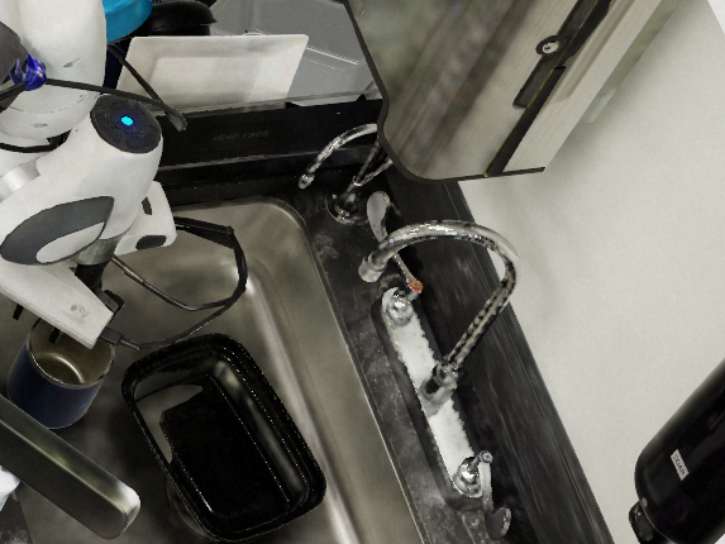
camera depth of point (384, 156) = 2.58m
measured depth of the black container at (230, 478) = 2.57m
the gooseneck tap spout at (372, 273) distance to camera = 2.32m
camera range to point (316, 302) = 2.60m
